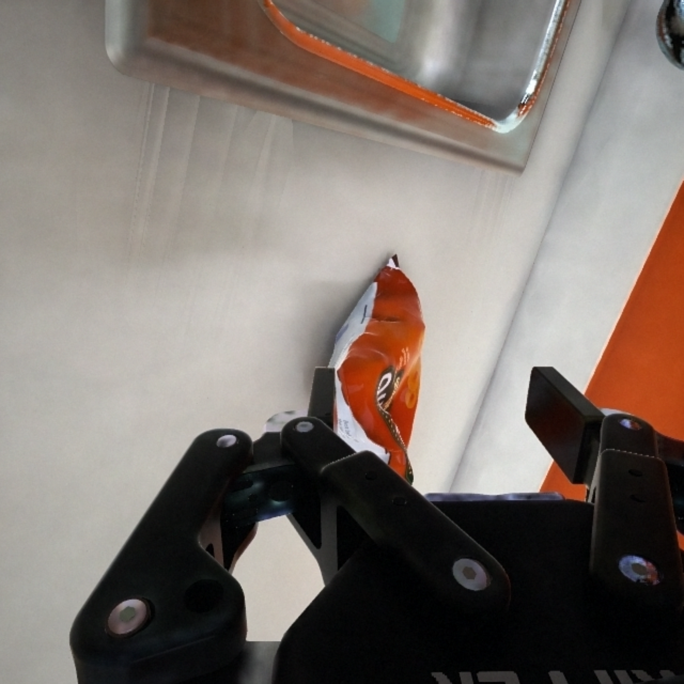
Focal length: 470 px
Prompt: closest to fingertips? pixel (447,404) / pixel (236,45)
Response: The answer is pixel (236,45).

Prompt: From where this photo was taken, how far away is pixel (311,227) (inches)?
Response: Depth: 9.6 inches.

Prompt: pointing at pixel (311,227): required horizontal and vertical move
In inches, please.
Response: About 1.8 inches to the left and 1.8 inches up.

